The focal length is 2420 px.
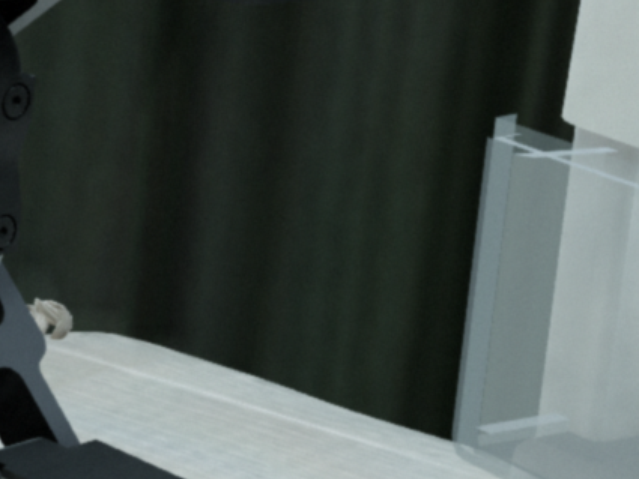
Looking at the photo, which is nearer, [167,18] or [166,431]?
[166,431]

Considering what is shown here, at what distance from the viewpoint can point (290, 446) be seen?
77.8 cm

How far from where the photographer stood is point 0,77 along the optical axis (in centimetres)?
40.1

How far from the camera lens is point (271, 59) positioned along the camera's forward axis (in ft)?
3.293

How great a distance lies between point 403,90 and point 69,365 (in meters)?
0.236

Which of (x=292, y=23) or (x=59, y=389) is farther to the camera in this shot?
(x=292, y=23)

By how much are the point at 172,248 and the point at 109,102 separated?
0.068 m

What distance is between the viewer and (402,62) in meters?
1.008

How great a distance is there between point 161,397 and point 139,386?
0.012 meters

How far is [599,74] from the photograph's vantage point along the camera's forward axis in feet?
1.182

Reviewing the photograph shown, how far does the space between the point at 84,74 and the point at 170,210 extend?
0.068 meters

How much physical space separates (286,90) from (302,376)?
12.5 centimetres

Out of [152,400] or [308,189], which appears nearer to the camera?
[152,400]

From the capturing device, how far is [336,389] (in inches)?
40.99

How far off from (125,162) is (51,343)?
0.160 m

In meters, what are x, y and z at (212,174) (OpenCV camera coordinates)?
(-0.045, -0.027, 1.015)

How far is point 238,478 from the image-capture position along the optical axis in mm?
743

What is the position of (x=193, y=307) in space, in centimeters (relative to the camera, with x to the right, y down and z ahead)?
(-5.3, 2.9, 102.8)

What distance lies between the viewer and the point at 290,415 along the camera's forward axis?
825mm

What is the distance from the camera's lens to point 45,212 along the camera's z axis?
101.5 centimetres

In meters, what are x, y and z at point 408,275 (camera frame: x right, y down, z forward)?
(0.038, 0.015, 1.033)
